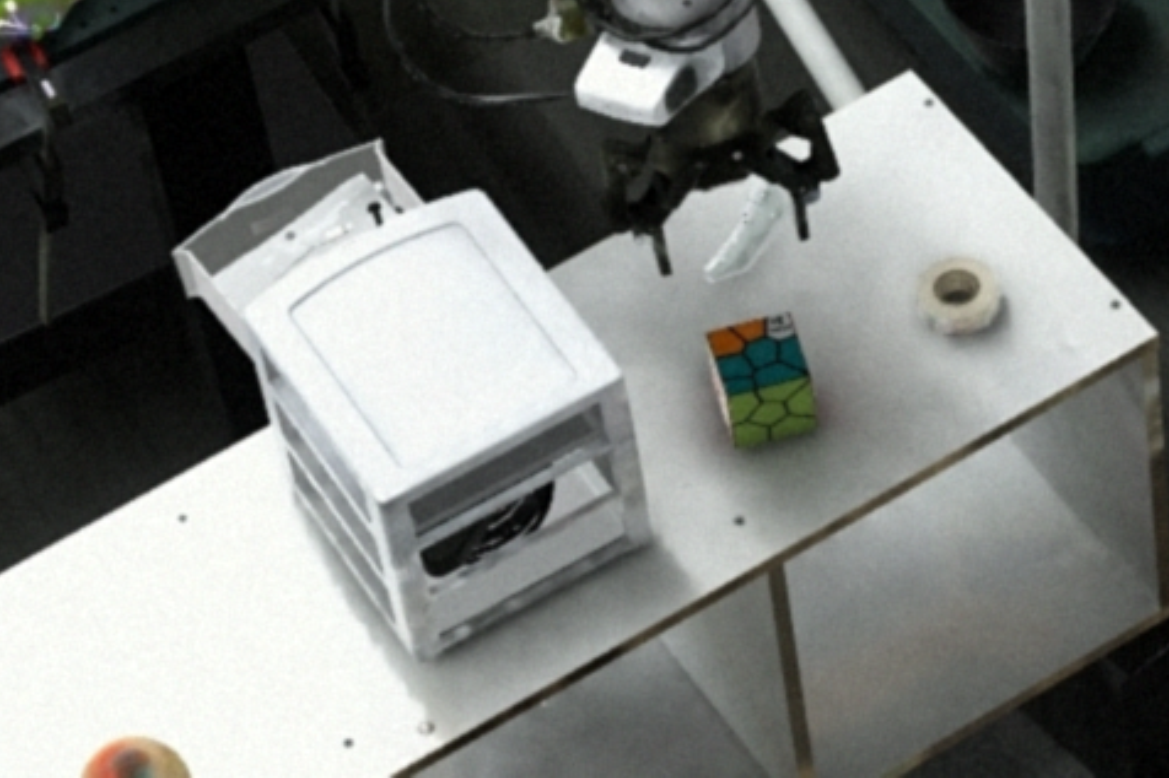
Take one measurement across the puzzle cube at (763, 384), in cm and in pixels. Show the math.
Physical span: about 8.0 cm
Opposite edges: (747, 322), (777, 438)
Span in the image = sqrt((777 - 747)^2 + (438 - 322)^2) = 120 px
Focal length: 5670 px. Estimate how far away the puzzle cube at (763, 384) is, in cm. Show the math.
Distance from the camera = focal length * physical span / span in the image = 5670 * 8.0 / 120 = 378.0 cm
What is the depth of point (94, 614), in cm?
374.1
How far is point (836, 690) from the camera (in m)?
3.975
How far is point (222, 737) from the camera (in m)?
3.658
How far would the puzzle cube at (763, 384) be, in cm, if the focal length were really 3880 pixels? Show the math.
Distance from the camera = focal length * physical span / span in the image = 3880 * 8.0 / 120 = 258.7 cm
